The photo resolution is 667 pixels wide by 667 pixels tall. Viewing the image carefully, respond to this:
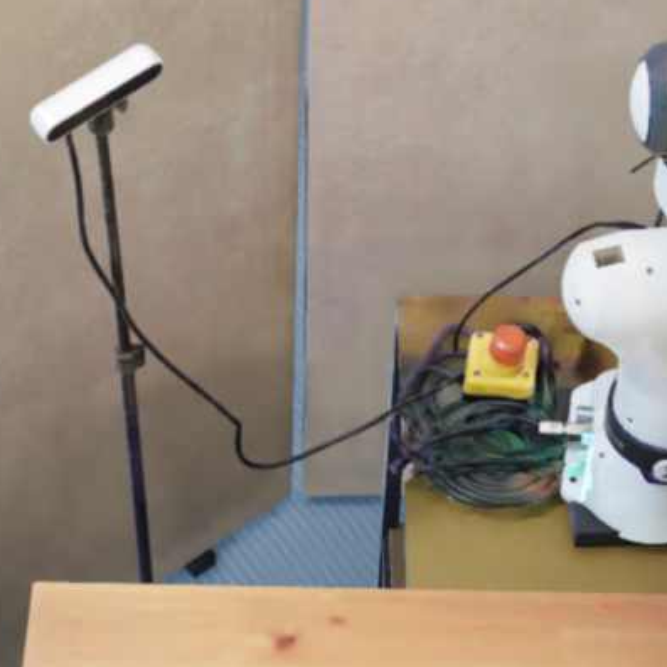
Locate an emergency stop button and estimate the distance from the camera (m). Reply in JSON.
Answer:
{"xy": [487, 378], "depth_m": 2.390}

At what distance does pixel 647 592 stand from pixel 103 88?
0.869m

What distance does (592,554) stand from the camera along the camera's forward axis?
7.581 ft

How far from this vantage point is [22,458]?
2.549 metres

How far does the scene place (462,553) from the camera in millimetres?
2311

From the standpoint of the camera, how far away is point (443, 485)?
2.336m

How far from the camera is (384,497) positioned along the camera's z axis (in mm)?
2805

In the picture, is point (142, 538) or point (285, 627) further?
point (142, 538)

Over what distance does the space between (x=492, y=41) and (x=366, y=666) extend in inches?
30.97

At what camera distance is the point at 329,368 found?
9.344ft

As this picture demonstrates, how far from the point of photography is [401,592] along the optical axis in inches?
81.63

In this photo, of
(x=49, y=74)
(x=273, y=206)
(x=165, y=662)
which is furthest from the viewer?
(x=273, y=206)

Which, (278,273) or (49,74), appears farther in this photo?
(278,273)

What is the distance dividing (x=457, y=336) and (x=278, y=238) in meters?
0.321

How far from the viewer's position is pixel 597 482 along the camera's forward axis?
2285 millimetres

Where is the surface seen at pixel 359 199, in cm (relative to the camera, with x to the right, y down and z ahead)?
(3.2, -16.2, 262.2)

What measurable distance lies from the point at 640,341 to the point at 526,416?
322 mm

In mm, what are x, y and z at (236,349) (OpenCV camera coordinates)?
(-122, 20, 2730)
